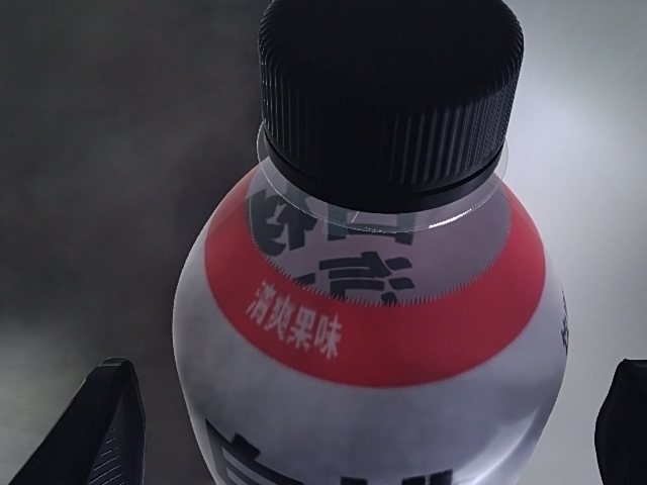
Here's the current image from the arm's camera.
Depth to point 391,407, please. (in cm)
Answer: About 9.6 cm
Estimate the distance between the camera and point 582,275. (in cm)
Answer: About 25.1 cm
What's the as-the-crow-flies distance from point 584,63 to point 2,55 (cm)?
Answer: About 12.8 cm
how far away is point 103,127 from point 582,275
(in cm)
Answer: About 18.7 cm
Between point 103,127 and point 556,265, which is further from where the shot was taken?
Answer: Point 556,265
How far is point 449,22 from point 556,265 (cm)?
Answer: About 16.6 cm
What's the depth of point 2,55 in this frame (cm)?
Answer: About 9.9 cm
